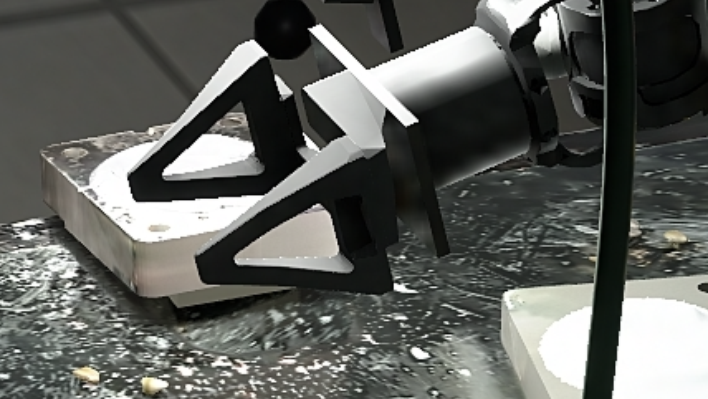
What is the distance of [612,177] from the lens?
208.1cm

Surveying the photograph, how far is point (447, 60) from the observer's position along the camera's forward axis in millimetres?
2279

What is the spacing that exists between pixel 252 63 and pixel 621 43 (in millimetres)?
277

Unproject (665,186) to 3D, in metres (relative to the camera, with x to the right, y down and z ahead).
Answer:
(0.153, -0.006, 2.702)

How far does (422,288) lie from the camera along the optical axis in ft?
8.525

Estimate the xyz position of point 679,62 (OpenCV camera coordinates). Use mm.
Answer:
(136, -57, 2300)

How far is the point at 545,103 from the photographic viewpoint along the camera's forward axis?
2279 millimetres

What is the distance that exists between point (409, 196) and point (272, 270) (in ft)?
0.226

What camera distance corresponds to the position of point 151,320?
8.413 feet

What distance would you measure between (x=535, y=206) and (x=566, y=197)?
0.018m

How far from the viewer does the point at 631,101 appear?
2069mm

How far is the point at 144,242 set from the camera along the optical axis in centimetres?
252.7

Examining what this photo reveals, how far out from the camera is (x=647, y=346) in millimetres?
2475

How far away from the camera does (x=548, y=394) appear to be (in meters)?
2.433

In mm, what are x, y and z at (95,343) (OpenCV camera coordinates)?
(-120, 66, 2543)
